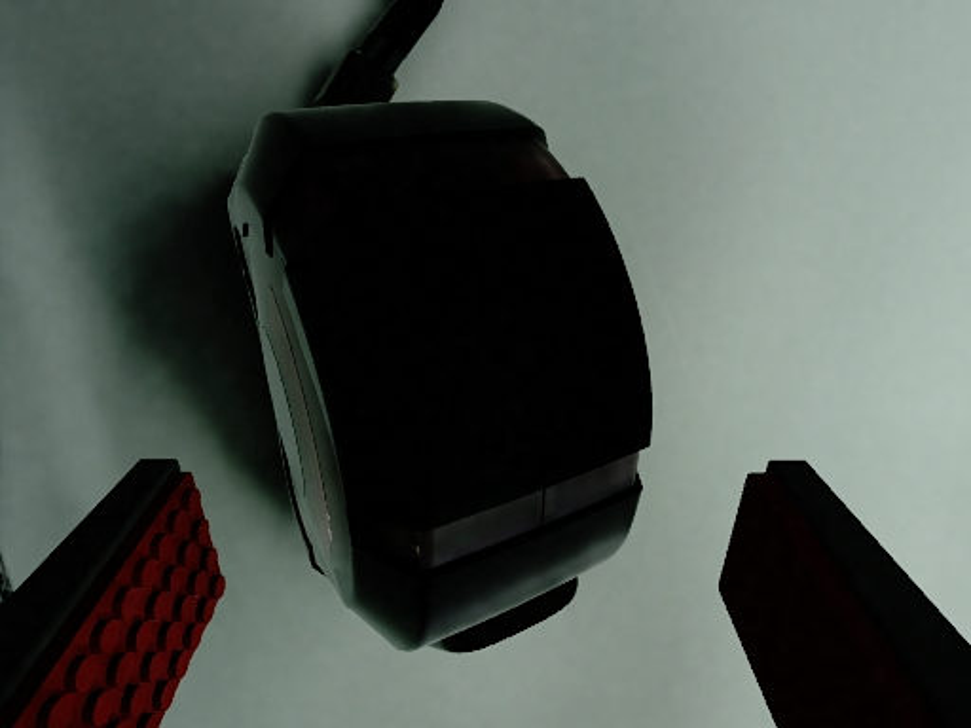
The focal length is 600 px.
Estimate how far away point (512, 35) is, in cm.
14.5
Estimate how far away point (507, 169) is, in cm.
7.5
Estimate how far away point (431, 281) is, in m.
0.063
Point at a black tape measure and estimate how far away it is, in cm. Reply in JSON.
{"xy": [522, 363], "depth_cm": 6.6}
